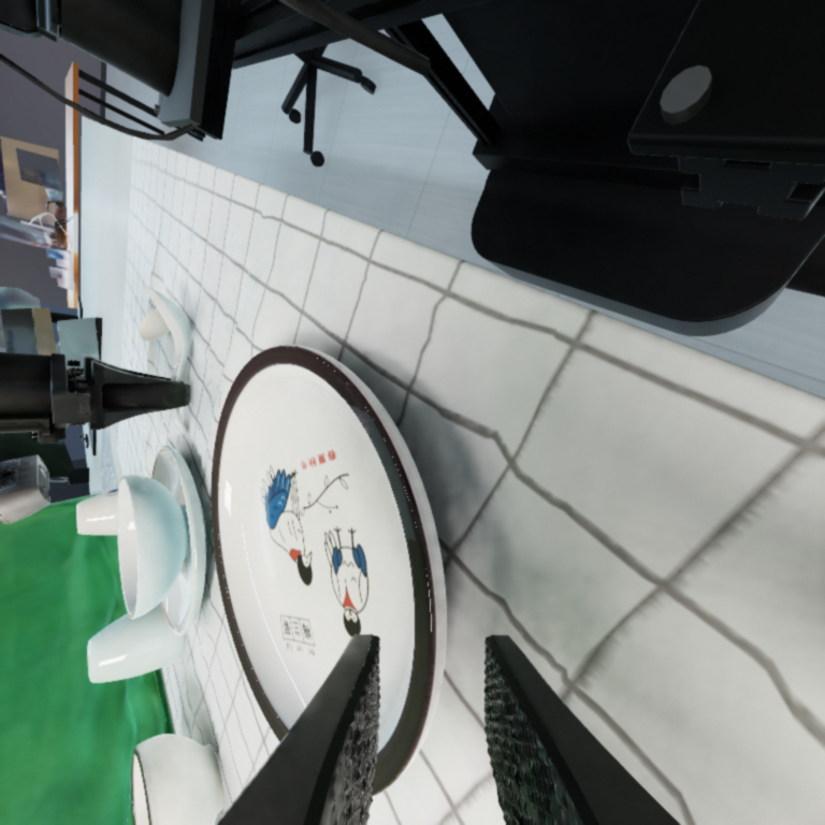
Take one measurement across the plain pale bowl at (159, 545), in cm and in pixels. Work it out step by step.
Actual size ≈ 10.8 cm
Edge pixels: (150, 478), (157, 604)
Size in the image = √((157 − 150)² + (604 − 478)²) = 126 px
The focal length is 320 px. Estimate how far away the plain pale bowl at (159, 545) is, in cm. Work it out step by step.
Depth = focal length × actual size / size in the image = 320 × 10.8 / 126 = 27.4 cm
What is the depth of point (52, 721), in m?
0.394
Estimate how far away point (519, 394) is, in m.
0.095
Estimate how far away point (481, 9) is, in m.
0.385
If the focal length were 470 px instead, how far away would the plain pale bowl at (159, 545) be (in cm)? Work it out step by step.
Depth = focal length × actual size / size in the image = 470 × 10.8 / 126 = 40.3 cm
